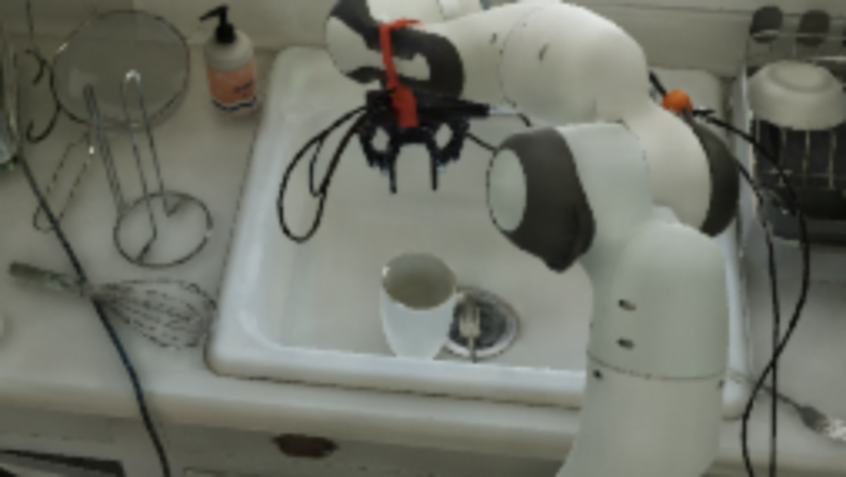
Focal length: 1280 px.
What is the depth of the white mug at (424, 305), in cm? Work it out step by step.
Actual size ≈ 9.1 cm
Endpoints: (383, 305), (455, 305)
Size in the image = 455 − 383 = 72 px
Distance from the camera = focal length × actual size ÷ size in the image = 1280 × 9.1 ÷ 72 = 161.8 cm
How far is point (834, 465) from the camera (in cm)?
140.4
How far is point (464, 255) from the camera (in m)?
1.842
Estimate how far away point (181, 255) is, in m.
1.633
